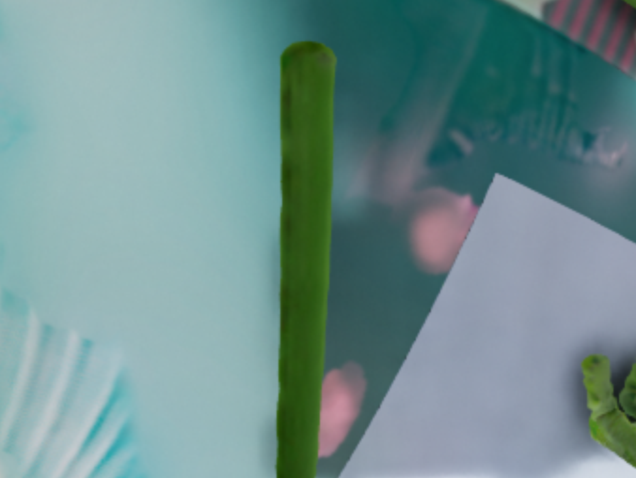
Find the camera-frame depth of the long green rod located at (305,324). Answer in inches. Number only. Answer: 2.6
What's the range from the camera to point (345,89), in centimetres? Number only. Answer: 11.3
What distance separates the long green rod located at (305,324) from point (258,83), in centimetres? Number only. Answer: 6.2
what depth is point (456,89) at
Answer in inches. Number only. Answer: 4.5
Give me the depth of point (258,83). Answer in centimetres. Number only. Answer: 11.1
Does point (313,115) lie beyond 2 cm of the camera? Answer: Yep
